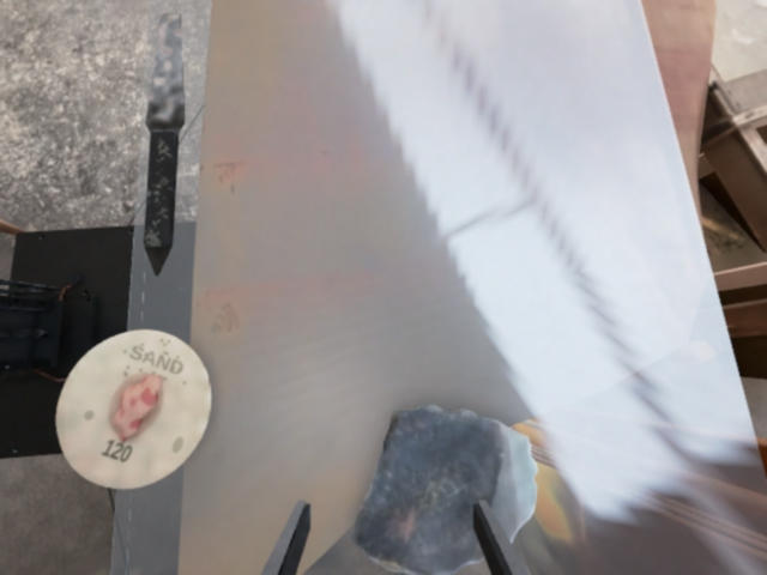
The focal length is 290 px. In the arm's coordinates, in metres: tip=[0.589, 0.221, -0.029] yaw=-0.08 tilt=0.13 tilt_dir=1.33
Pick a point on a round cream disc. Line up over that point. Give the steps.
Round cream disc: pixel (120, 462)
Spot straight below the gripper: (390, 491)
Offset right in the image: about -0.162 m
Offset up in the image: about 0.013 m
Image right, in the arm's axes = (cos(yaw), sin(yaw)) = (cos(-0.08), sin(-0.08)) = (0.997, -0.080)
Image up, in the arm's axes = (-sin(yaw), cos(yaw)) = (0.080, 0.997)
Move = offset right * image right + offset up * image up = -0.162 * (0.997, -0.080) + 0.013 * (0.080, 0.997) = (-0.160, 0.026) m
Target = tip + move = (0.589, 0.221) + (-0.160, 0.026) = (0.429, 0.247) m
Length of the move = sqrt((-0.160)^2 + 0.026^2) = 0.162 m
Lined up before the move (within 0.02 m)? 0.162 >= 0.02, so no
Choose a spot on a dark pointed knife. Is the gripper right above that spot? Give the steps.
Dark pointed knife: pixel (159, 119)
Spot straight below the gripper: (390, 491)
Offset right in the image: about -0.167 m
Offset up in the image: about 0.244 m
Image right, in the arm's axes = (cos(yaw), sin(yaw)) = (cos(-0.08), sin(-0.08)) = (0.997, -0.080)
Image up, in the arm's axes = (-sin(yaw), cos(yaw)) = (0.080, 0.997)
Move = offset right * image right + offset up * image up = -0.167 * (0.997, -0.080) + 0.244 * (0.080, 0.997) = (-0.147, 0.257) m
Target = tip + move = (0.589, 0.221) + (-0.147, 0.257) = (0.442, 0.478) m
Length of the move = sqrt((-0.147)^2 + 0.257^2) = 0.296 m
Lined up (within 0.02 m)? 0.296 >= 0.02, so no
